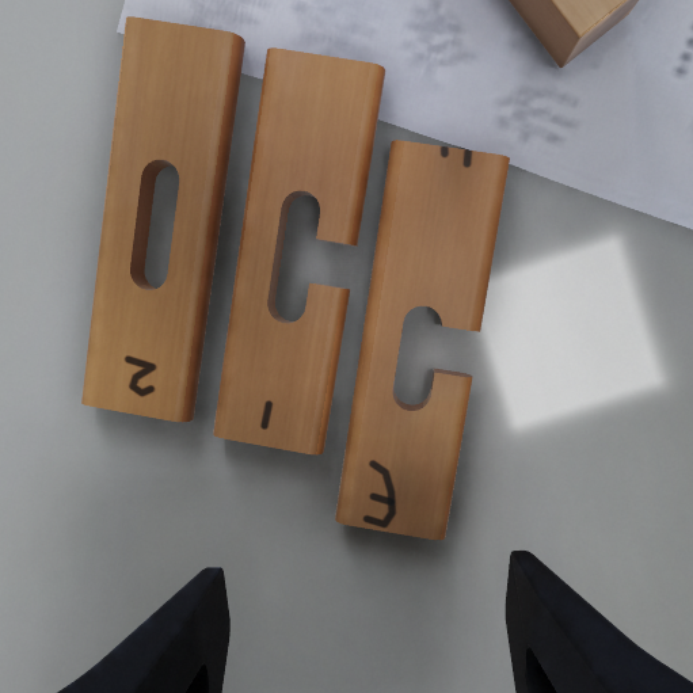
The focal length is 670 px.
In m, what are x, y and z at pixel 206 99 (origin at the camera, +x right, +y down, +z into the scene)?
(-0.032, -0.057, 0.157)

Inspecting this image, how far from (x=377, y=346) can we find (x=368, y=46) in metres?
0.071

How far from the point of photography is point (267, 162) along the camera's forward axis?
0.156 metres

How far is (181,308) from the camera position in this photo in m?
0.162

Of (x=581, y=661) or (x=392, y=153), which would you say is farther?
(x=392, y=153)

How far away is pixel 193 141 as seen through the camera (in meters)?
0.158

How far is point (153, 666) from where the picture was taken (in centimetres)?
7.8

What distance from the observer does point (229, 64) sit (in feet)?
0.511

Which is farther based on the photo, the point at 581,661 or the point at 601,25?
the point at 601,25

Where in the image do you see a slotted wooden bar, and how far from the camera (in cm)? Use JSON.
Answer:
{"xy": [193, 75], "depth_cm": 15.6}

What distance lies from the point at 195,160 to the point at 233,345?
0.044 m

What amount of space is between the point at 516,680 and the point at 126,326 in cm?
11.6

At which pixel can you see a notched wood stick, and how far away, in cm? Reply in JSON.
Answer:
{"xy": [412, 463], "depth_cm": 15.9}

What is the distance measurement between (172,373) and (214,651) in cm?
7.6

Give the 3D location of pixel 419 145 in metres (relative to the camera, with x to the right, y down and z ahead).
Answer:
(0.017, -0.046, 0.152)

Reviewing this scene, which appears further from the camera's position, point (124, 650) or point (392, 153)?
point (392, 153)

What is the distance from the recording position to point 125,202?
0.161 metres

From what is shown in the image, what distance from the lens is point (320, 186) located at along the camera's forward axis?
0.156 meters

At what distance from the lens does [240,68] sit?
160mm
